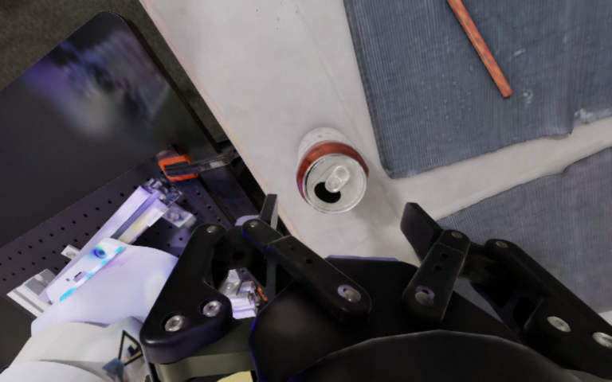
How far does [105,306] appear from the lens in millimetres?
257

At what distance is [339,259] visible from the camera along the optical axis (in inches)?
3.87

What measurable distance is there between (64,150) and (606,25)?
0.68 metres

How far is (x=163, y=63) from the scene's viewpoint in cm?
93.5

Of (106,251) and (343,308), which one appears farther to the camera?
(106,251)

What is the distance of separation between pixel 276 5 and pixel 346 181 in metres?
0.20

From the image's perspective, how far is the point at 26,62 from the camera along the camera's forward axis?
933mm

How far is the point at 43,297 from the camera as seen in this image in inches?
14.54

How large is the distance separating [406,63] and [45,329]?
46.8 centimetres

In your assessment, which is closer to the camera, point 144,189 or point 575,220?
point 144,189

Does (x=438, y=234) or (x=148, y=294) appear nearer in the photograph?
(x=438, y=234)

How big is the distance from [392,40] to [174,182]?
0.33 metres

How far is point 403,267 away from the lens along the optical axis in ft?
0.31

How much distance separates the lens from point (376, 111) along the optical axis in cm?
28.9

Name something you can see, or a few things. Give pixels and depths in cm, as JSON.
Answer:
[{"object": "thin orange-brown rod", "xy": [476, 38], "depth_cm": 25.3}]

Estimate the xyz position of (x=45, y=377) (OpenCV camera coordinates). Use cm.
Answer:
(-21.3, 15.3, 19.4)

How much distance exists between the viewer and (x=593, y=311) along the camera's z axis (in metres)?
0.08

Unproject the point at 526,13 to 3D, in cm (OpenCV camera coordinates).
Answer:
(23.4, -18.8, 25.1)
